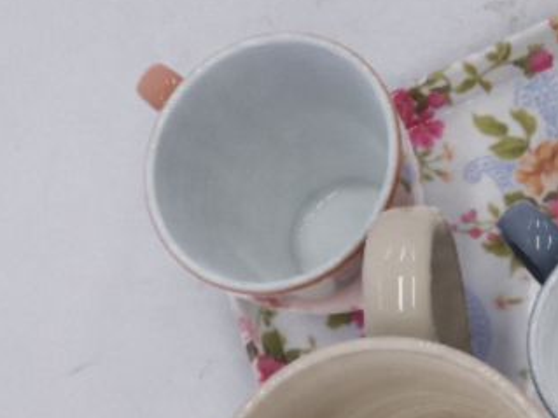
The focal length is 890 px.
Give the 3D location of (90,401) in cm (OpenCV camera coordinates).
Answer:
(-8.2, 8.5, 39.1)

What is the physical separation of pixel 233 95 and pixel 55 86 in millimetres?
167

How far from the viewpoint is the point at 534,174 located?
0.348 metres

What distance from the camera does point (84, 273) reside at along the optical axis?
41.1 centimetres

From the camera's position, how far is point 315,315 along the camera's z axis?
1.190 ft

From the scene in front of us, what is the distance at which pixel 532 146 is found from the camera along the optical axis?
0.352m

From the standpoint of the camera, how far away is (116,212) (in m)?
0.414

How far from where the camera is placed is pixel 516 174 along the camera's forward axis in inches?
13.81

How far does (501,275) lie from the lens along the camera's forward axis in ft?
1.118

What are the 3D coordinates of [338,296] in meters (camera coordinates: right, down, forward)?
(0.019, 0.028, 0.281)

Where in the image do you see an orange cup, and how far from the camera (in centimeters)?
[291,168], 35.0 centimeters

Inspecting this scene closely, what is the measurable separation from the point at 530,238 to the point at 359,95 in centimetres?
7.4

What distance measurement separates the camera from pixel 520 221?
0.274 m
